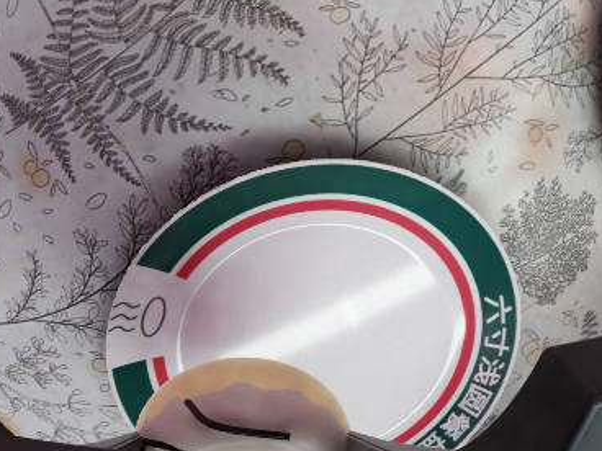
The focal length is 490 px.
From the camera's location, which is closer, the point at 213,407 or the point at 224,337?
the point at 213,407

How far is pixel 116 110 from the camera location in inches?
6.98

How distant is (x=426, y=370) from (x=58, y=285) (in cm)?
17.4

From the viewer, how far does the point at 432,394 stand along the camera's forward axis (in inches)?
8.87

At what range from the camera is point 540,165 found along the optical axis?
0.658 ft

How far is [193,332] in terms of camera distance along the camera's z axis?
204mm

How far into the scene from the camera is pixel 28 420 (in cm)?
22.2

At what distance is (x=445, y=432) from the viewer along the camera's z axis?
0.224 m

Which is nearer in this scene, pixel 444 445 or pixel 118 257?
pixel 118 257

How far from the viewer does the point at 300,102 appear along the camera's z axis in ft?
0.601

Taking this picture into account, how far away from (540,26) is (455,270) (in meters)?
0.111

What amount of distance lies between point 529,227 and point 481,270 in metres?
0.034

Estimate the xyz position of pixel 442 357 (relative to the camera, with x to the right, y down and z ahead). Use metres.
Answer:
(0.068, 0.062, 0.219)

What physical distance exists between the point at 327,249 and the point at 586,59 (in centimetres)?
14.6

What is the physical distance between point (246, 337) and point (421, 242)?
8.4cm

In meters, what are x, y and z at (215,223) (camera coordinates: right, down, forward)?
(-0.033, -0.001, 0.183)

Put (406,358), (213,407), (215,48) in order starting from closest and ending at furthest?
(213,407)
(215,48)
(406,358)

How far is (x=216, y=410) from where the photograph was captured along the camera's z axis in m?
0.122

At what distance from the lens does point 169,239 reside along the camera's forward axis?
179mm

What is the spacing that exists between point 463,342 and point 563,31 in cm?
14.5

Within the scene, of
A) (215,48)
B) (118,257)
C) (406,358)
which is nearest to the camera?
(215,48)

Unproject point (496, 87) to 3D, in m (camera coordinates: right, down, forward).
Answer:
(0.084, -0.055, 0.188)
